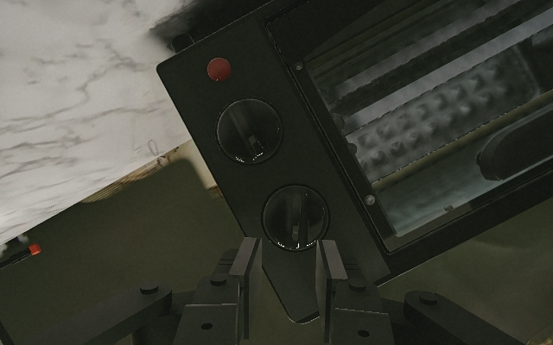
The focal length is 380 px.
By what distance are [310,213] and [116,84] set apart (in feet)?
0.54

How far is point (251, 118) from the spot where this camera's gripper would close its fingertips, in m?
0.09

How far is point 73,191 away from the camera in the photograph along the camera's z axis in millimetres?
484

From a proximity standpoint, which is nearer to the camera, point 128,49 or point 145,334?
point 145,334

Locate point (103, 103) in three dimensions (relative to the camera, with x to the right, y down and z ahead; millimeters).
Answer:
(-129, -52, 282)

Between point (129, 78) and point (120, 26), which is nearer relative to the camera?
point (120, 26)

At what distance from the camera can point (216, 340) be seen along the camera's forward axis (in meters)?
0.08

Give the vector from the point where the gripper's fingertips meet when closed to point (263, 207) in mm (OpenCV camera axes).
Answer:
(-12, -18, 67)

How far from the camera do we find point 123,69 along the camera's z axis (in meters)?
0.25

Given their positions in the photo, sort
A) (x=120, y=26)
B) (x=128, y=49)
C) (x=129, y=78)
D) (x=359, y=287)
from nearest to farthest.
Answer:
(x=359, y=287) < (x=120, y=26) < (x=128, y=49) < (x=129, y=78)

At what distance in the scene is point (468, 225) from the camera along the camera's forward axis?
213 mm

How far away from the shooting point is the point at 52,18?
170 mm

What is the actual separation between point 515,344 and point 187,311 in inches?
2.89

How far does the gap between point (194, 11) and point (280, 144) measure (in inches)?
3.76

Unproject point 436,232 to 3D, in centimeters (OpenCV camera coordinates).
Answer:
(9.1, 3.4, 21.5)

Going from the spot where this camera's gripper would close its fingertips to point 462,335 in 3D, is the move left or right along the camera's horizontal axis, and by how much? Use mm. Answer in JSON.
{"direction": "right", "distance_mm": 38}

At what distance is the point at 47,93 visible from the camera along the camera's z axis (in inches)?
9.01

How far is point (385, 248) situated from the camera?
0.727 ft

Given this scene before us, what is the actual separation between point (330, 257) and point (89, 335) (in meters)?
0.08

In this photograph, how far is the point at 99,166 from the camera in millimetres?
441

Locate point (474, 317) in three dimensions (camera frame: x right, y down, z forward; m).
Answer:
(0.049, 0.036, 0.095)

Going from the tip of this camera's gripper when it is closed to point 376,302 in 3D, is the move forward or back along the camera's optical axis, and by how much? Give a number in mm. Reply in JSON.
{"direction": "back", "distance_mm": 48}

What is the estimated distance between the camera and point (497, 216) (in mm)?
212

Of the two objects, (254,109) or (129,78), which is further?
(129,78)

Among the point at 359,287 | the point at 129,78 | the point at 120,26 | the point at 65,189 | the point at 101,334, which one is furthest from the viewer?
the point at 65,189

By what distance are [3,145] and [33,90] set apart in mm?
75

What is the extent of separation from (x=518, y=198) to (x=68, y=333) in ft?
0.73
